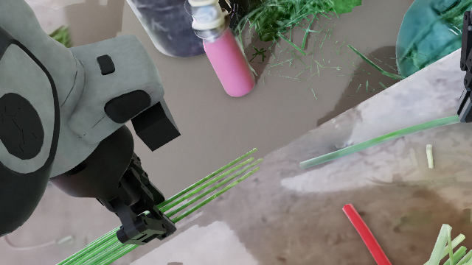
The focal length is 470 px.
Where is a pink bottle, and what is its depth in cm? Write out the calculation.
Position in the image: (241, 82)
Opposite edges: (215, 71), (245, 56)
Apparent size = sqrt((245 - 215)**2 + (71 - 56)**2) = 34 px
Physical size ~ 7.1 cm
Depth = focal length * physical size / apparent size = 470 * 7.1 / 34 = 98.1 cm
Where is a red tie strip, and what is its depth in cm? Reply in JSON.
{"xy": [363, 230], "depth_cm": 46.4}
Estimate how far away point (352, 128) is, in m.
0.541
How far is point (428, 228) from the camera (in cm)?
44.7
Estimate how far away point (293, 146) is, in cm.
55.3
